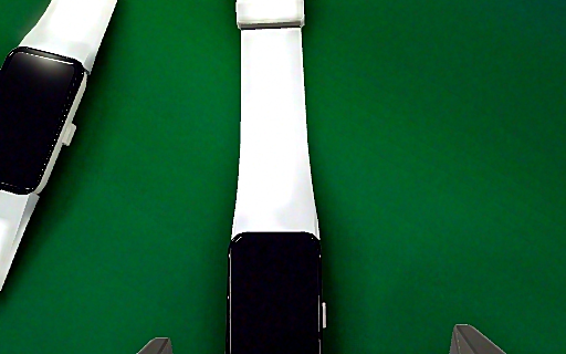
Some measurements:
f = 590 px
**Question:** How far across, left or right, is the white watch strap seen at (271, 84) from the jaws? Answer in metres.
**Answer:** 0.011 m to the left

**Question:** What lateral and vertical jog brings the TCP onto the line toward pixel (220, 8)? Answer in metres.
**Answer:** 0.028 m to the left / 0.042 m up

**Question:** Looking at the image, how far left or right of the fingertips is pixel (115, 204)? Answer in metres.
**Answer:** 0.054 m to the left

**Question:** how much up/down does the arm need to go, in the end effector's frame, to face the white watch strap seen at (271, 84) straight on
Answer in metres.
**Answer:** 0.025 m up

**Question:** Can you confirm the jaws are lined up with pixel (73, 173) to within 0.03 m? (Y/N)
**Answer:** N

